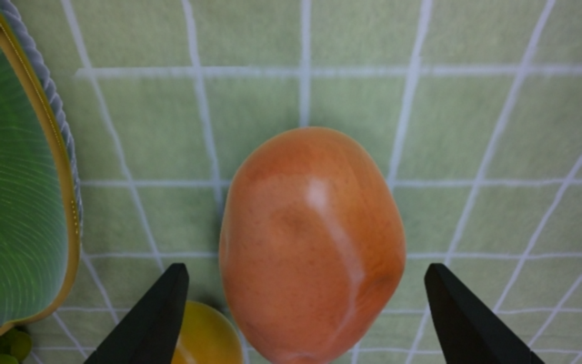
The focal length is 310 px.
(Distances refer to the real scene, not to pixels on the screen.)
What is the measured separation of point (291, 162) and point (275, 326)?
0.170 feet

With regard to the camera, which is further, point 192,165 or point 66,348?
point 66,348

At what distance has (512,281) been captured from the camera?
0.175 m

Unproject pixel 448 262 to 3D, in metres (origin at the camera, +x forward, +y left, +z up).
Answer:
(0.169, -0.085, -0.043)

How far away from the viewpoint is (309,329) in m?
0.097

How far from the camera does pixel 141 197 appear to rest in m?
0.146

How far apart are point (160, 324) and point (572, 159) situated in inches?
6.69

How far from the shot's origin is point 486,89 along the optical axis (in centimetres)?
11.6

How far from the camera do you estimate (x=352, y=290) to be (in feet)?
0.301

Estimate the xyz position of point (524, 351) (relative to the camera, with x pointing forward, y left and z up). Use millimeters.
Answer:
(81, -60, -44)

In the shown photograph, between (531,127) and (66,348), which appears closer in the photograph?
(531,127)

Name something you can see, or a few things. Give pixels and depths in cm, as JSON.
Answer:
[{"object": "pinkish-orange potato", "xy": [329, 243], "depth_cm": 8.7}]

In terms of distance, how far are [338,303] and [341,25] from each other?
89 millimetres

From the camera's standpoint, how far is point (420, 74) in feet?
0.370

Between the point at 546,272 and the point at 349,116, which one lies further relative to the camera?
the point at 546,272

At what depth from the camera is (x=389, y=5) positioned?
0.101 meters

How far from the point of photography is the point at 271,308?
0.097 m

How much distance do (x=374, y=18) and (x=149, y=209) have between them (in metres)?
0.126
